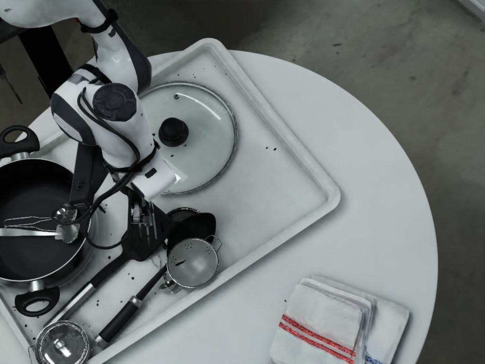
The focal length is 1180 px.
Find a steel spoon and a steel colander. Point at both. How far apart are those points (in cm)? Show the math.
Steel spoon: pixel (70, 234), depth ≈ 225.8 cm
Steel colander: pixel (196, 273), depth ≈ 222.2 cm
Difference in the image plane ≈ 25.3 cm
Depth difference = 225.8 − 222.2 = 3.6 cm
Total distance = √(difference in the image plane² + depth difference²) = √(25.3² + 3.6²) = 25.6 cm
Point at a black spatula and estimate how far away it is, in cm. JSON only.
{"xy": [130, 244], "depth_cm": 225.1}
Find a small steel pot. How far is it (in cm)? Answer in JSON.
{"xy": [39, 336], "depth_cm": 216.8}
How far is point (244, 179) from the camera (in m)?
2.290
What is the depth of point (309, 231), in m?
2.243
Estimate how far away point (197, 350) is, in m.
2.172
